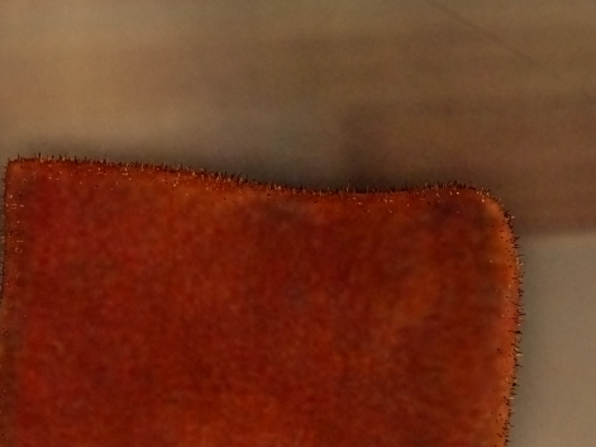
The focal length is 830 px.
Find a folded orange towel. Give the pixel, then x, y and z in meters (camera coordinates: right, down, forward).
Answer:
(291, 391), at (-0.001, 0.034, 0.169)

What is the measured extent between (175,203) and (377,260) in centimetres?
4.2

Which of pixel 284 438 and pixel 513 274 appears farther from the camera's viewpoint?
pixel 284 438

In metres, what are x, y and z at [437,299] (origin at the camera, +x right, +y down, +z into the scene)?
(0.026, 0.014, 0.153)

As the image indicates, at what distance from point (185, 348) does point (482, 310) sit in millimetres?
60

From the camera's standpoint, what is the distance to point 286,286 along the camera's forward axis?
0.164 metres

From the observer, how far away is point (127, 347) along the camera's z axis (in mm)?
166

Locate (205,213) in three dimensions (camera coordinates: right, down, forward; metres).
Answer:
(-0.019, -0.002, 0.165)

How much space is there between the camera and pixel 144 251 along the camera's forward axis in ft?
0.545

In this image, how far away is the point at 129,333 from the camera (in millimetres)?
166

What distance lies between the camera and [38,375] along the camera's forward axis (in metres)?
0.167

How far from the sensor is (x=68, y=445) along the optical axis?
0.168 meters

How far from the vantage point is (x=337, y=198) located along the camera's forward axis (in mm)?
161

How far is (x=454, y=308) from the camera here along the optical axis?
152 millimetres

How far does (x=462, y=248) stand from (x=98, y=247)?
0.072m

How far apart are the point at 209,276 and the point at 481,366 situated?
56 mm
